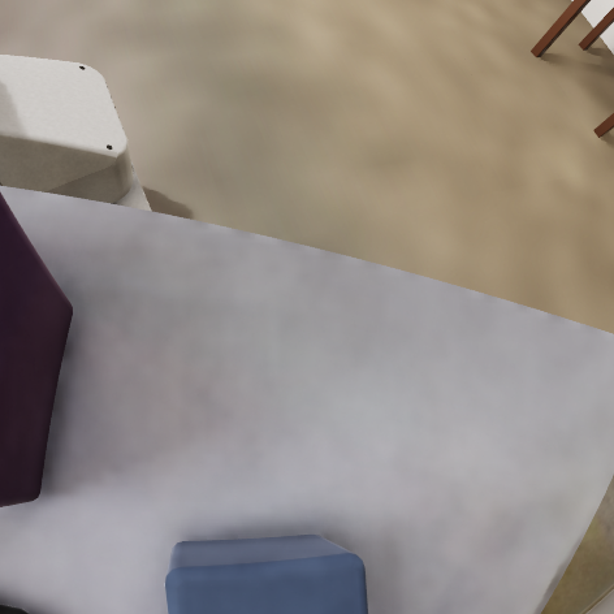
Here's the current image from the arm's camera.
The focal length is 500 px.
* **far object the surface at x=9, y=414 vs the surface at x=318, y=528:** surface at x=318, y=528
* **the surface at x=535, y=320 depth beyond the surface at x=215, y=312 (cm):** 2.2
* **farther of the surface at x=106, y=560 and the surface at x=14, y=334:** surface at x=106, y=560
